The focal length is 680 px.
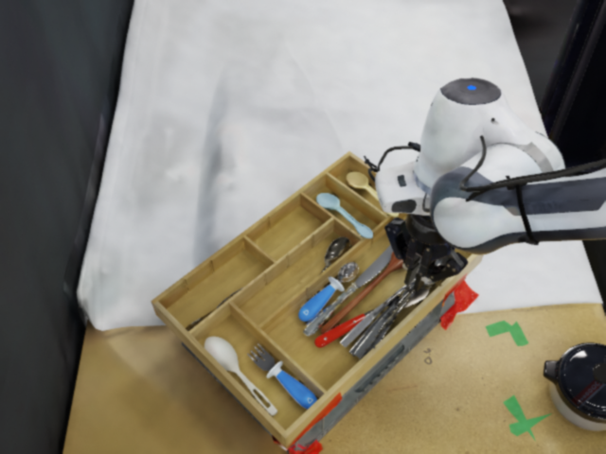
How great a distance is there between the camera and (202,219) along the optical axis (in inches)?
50.92

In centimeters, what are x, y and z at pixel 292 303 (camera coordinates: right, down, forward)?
(-1.7, 11.6, 103.2)

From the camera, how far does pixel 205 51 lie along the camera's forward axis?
5.290ft

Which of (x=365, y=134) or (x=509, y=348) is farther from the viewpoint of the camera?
(x=365, y=134)

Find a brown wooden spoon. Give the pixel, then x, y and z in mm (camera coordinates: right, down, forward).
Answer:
(391, 268), at (143, 66, 1092)

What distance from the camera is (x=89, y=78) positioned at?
1324 millimetres

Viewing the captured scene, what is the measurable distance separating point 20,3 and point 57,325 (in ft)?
1.669

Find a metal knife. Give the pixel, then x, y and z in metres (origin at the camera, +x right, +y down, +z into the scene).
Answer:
(365, 277), at (0.101, 0.081, 1.086)

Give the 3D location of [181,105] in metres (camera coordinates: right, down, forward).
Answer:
(-0.268, -0.268, 1.493)

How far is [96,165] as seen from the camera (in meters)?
1.351

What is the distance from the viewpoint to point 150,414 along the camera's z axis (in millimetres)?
1088

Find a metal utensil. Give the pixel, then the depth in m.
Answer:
[380,338], 1.013 m

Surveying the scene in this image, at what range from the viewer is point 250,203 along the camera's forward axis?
4.113 ft

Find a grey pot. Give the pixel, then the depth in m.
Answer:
[592,423], 1.032 m

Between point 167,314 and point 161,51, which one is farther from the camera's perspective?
point 161,51

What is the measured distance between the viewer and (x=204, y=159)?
4.606ft

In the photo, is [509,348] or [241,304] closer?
[241,304]

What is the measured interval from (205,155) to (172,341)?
0.421m

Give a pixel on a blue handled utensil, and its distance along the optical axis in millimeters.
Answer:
(307, 310), 1039 millimeters

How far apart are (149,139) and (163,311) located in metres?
0.512

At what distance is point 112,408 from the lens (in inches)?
43.15

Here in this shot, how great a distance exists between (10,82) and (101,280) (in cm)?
37.4
